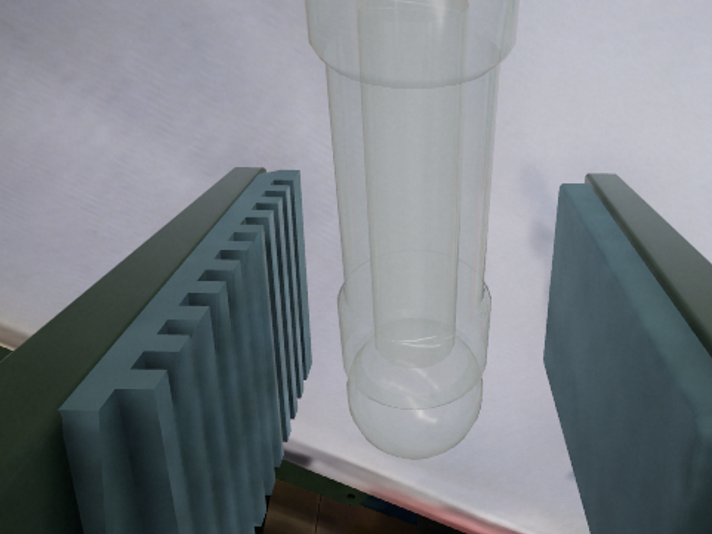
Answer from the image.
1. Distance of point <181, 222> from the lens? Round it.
Its depth is about 6 cm.
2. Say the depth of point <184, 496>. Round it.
Depth: 4 cm.
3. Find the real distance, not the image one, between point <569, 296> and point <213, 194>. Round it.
Around 4 cm, point to point.
